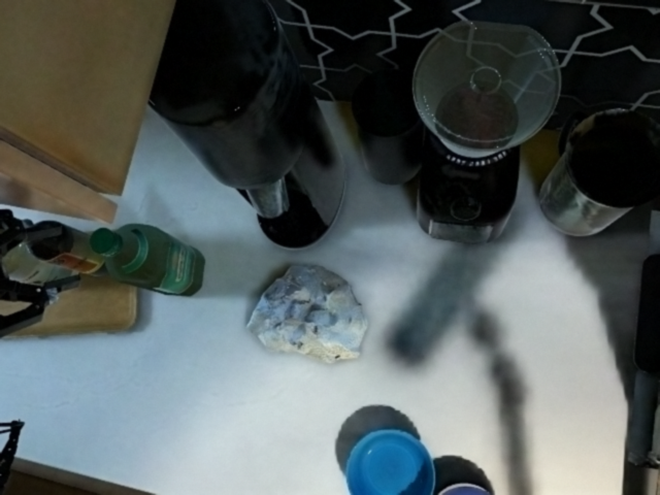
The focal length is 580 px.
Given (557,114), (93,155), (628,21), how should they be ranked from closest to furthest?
(93,155), (628,21), (557,114)

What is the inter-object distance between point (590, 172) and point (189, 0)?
2.003 ft

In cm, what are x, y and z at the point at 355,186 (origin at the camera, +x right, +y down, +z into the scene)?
(3.9, -9.5, 89.4)

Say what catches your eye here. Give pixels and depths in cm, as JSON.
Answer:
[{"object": "canister", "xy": [578, 197], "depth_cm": 69.6}, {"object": "black grinder", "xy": [475, 101], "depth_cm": 62.1}, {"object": "green bottle", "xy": [162, 267], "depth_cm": 75.2}]

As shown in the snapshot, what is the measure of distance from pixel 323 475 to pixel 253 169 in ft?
1.539

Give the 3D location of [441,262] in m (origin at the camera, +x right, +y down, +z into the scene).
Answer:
(0.165, 0.022, 0.851)

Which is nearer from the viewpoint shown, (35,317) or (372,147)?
(35,317)

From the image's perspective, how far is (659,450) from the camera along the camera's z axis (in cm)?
71.1

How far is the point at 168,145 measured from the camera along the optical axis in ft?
3.137

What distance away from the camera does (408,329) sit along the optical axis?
33.04 inches

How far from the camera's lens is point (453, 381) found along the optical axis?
0.816m

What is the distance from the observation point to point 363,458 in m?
0.806

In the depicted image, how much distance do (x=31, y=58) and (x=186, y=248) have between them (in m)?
0.499

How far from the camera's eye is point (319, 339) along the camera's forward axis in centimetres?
81.4

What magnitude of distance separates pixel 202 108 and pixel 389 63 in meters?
0.369

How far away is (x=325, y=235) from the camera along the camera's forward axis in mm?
886

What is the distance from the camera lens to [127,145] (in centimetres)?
46.4

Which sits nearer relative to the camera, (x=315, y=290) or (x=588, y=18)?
(x=588, y=18)
